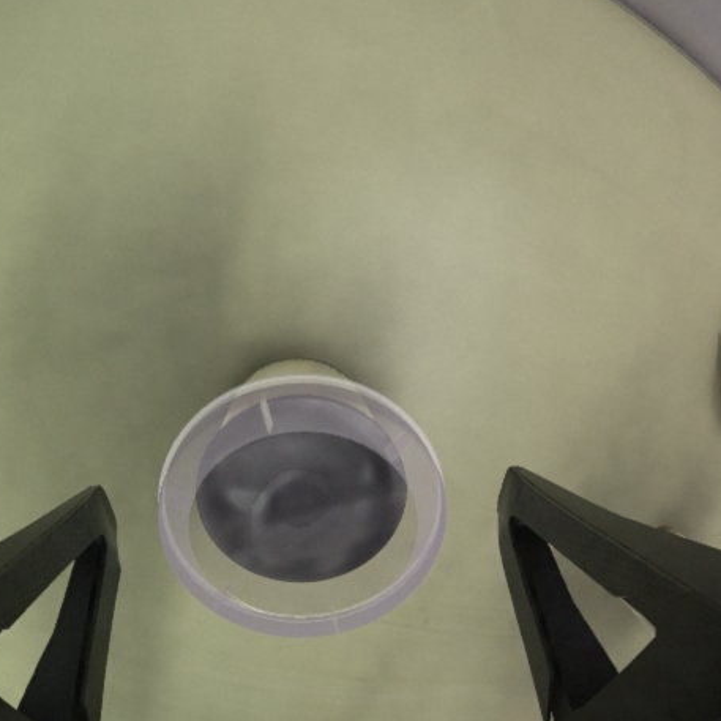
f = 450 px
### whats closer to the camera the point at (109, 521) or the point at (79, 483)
The point at (109, 521).

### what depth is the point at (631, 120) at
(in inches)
6.8 inches.

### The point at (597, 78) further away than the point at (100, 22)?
Yes.

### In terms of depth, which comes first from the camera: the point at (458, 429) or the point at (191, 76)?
The point at (191, 76).

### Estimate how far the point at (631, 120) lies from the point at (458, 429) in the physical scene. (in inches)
6.9 inches.

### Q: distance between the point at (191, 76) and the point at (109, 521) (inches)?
6.3 inches.

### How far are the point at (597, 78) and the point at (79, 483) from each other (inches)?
12.1 inches.

